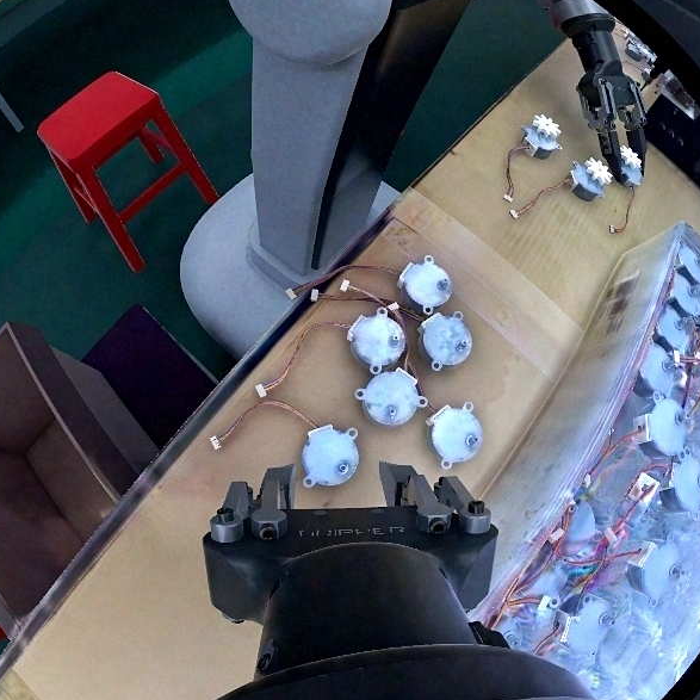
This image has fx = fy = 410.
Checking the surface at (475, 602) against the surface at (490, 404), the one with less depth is the surface at (475, 602).
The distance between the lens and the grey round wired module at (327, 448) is 26 cm.
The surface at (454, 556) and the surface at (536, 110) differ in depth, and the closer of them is the surface at (454, 556).
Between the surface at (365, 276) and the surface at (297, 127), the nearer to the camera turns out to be the surface at (365, 276).
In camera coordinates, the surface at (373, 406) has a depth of 27 cm.
